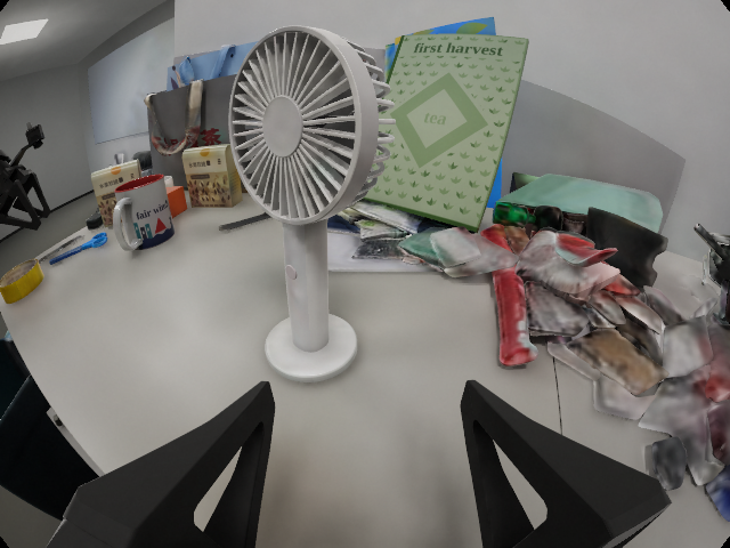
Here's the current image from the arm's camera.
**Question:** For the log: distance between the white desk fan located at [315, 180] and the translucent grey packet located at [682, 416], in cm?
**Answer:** about 32.4 cm

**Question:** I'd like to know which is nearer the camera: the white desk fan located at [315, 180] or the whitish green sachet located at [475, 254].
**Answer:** the white desk fan

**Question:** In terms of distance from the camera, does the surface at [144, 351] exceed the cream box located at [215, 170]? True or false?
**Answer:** false

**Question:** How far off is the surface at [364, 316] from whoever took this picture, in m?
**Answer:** about 0.270 m

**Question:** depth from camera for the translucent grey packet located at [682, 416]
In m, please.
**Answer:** about 0.135 m

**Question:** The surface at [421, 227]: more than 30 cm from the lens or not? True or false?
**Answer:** true

